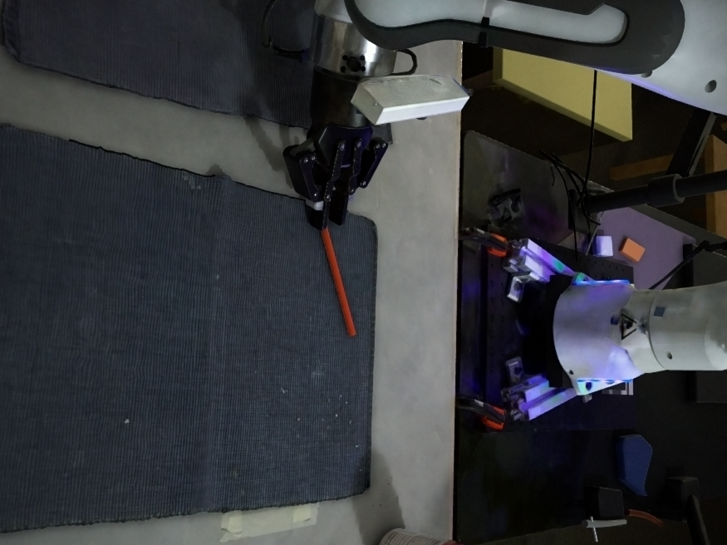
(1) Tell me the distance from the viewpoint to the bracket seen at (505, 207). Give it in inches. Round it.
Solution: It's roughly 41 in from the lens.
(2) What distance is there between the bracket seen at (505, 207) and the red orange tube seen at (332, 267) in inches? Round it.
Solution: Around 15 in, point to point.
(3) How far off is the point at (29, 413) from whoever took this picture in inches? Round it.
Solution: Depth: 22 in.
